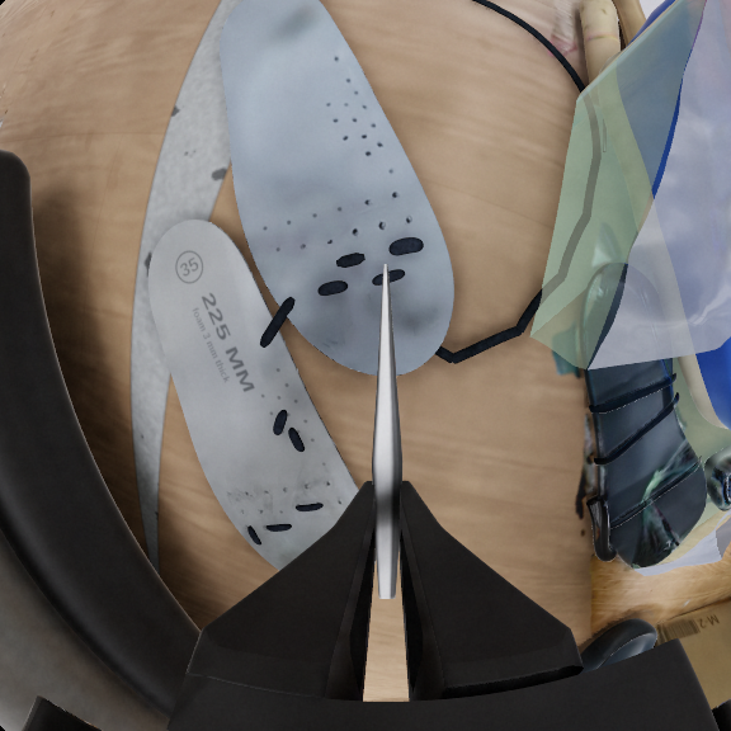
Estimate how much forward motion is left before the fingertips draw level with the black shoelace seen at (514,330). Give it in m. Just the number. 0.067
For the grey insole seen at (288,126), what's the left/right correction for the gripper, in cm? left: 4.7
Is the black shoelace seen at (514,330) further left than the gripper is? No.
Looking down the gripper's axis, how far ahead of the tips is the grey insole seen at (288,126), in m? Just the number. 0.084
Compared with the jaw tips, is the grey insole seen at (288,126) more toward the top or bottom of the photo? Top.
